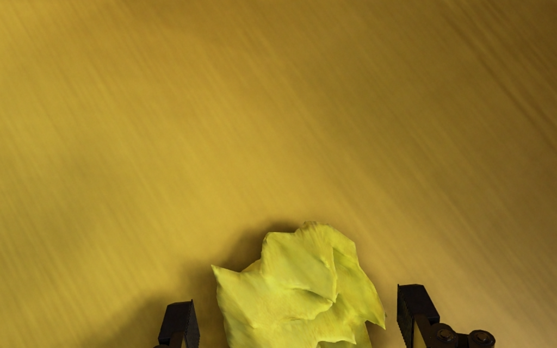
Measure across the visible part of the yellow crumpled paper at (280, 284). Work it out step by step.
Real span ≈ 5.4 cm
Opposite edges: (217, 284), (373, 284)
Span in pixels = 373 - 217 = 156 px
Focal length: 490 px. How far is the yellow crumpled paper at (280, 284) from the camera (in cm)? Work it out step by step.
Distance = focal length * real span / span in pixels = 490 * 5.4 / 156 = 17.0 cm
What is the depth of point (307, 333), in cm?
15.9
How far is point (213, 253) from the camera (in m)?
0.203
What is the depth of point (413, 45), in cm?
22.5
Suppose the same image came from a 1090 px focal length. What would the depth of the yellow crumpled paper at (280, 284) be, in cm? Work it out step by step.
Distance = focal length * real span / span in pixels = 1090 * 5.4 / 156 = 37.7 cm
